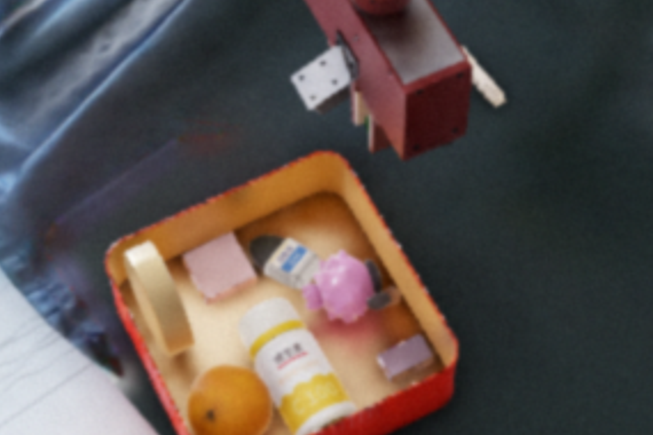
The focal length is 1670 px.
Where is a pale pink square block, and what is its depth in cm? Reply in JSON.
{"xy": [227, 262], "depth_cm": 111.9}
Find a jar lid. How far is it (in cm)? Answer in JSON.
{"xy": [152, 273], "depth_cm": 104.7}
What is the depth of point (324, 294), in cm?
107.5
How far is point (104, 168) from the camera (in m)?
1.174
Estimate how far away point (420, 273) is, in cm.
112.4
